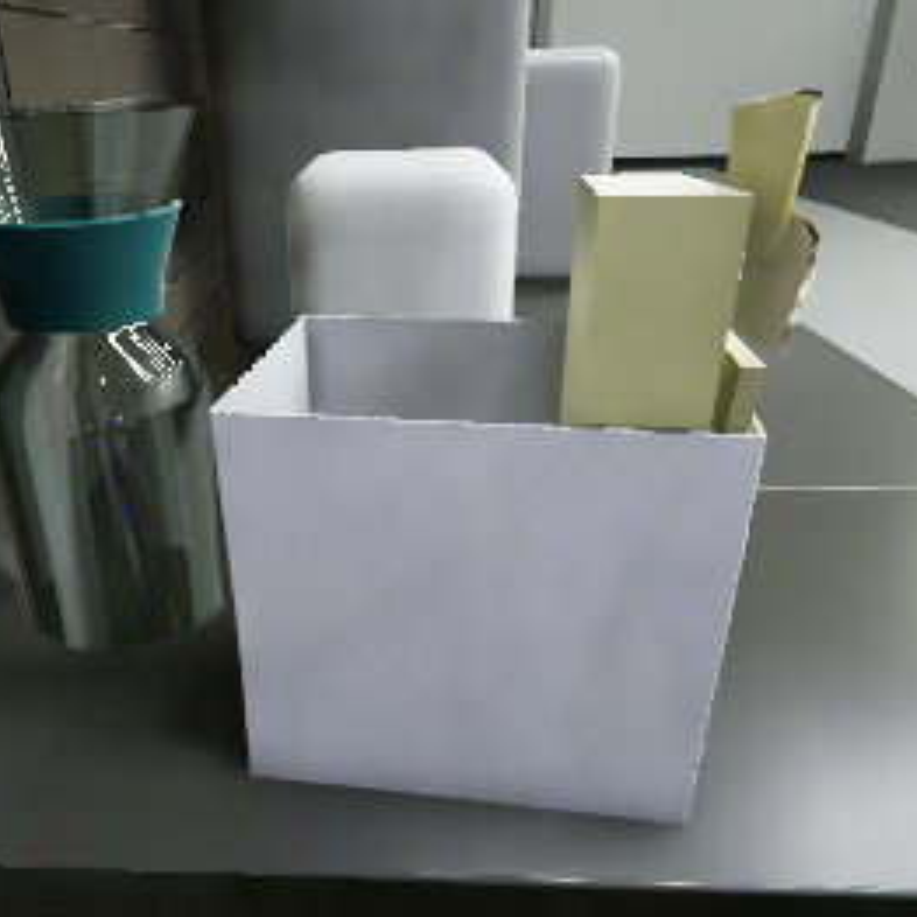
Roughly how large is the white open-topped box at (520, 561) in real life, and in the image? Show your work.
Real size ~ 16.2 cm
Endpoints: (224, 528), (737, 586)
Size in the image = sqrt((737 - 224)**2 + (586 - 528)**2) = 516 px
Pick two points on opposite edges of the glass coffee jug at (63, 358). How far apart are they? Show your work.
Real size ~ 23.2 cm
Endpoints: (45, 108), (86, 654)
Size in the image = sqrt((86 - 45)**2 + (654 - 108)**2) = 548 px
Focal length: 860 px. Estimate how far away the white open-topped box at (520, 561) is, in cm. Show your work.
Depth = focal length * real size / size in the image = 860 * 16.2 / 516 = 27.0 cm
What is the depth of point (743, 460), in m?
0.24
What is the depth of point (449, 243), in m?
0.55
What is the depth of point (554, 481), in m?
0.26
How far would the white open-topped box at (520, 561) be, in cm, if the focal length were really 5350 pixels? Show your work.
Depth = focal length * real size / size in the image = 5350 * 16.2 / 516 = 168.0 cm
